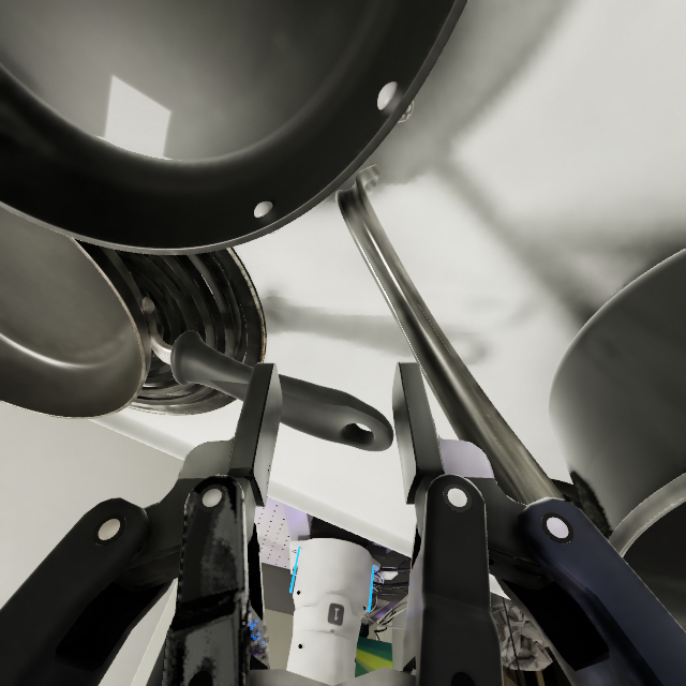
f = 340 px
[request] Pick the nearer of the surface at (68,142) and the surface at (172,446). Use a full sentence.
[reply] Looking at the surface at (68,142) and the surface at (172,446), what sits nearer the lens is the surface at (68,142).
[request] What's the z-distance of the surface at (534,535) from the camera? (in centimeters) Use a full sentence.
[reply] The distance between the lens and the surface at (534,535) is 6.8 centimetres.
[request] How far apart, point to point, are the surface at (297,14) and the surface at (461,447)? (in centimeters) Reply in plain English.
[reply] Straight-line distance, the surface at (297,14) to the surface at (461,447): 17.4 centimetres.
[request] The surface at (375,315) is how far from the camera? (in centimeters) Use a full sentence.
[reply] Looking through the camera, the surface at (375,315) is about 24.1 centimetres away.
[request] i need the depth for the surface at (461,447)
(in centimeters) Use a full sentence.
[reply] The z-distance from the camera to the surface at (461,447) is 8.8 centimetres.
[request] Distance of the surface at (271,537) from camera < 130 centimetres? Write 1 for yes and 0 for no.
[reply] 1
